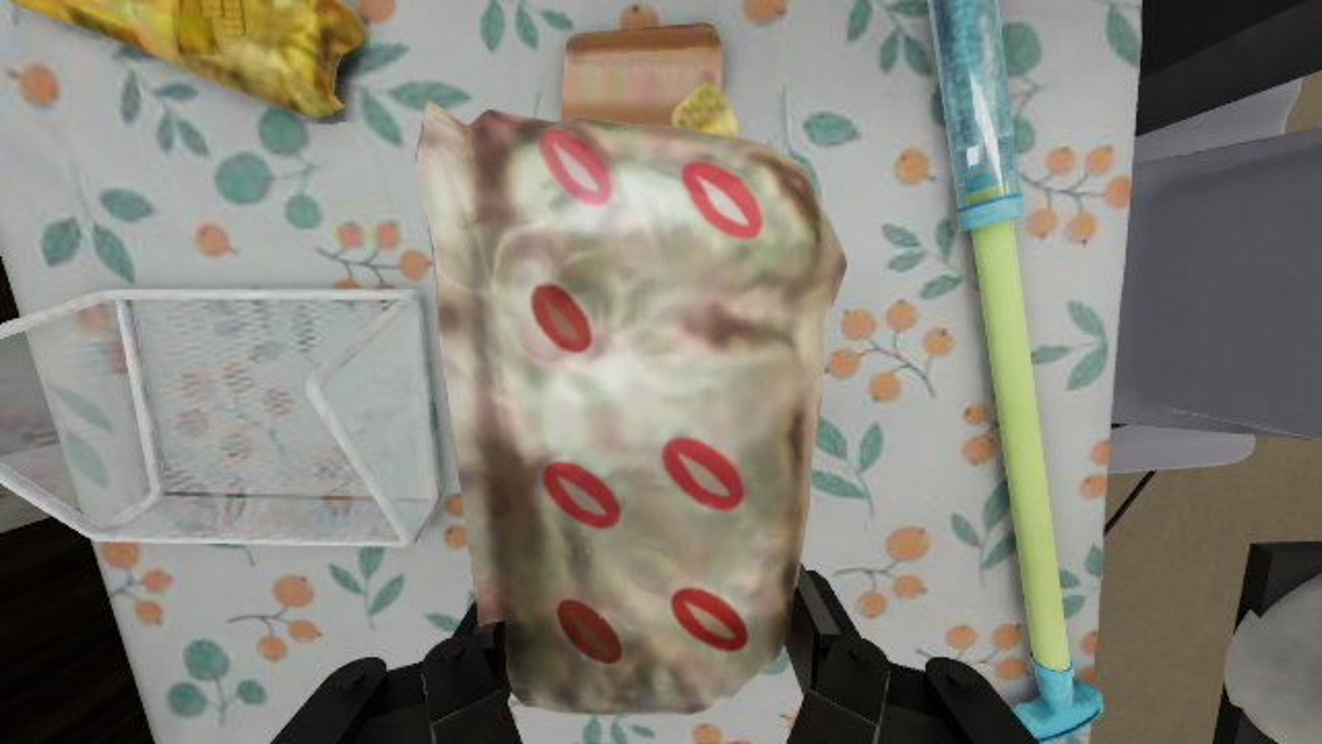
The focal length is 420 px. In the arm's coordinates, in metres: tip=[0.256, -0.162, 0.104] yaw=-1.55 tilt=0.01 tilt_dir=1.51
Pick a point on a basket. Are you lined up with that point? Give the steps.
Basket: pixel (201, 414)
Spot straight below the gripper: (658, 539)
Gap right in the image ≈ -0.312 m
Gap up in the image ≈ 0.016 m
Image right, in the arm's axes = (cos(yaw), sin(yaw)) = (cos(-1.55), sin(-1.55)) = (0.021, -1.000)
Image up, in the arm's axes = (-sin(yaw), cos(yaw)) = (1.000, 0.021)
Move = gap right × image right + gap up × image up = -0.312 × (0.021, -1.000) + 0.016 × (1.000, 0.021) = (0.009, 0.312) m
Target = tip + move = (0.256, -0.162) + (0.009, 0.312) = (0.265, 0.150) m
Distance to move = √(0.009² + 0.312²) = 0.312 m
Lined up (within 0.02 m)? 0.312 ≥ 0.02, so no
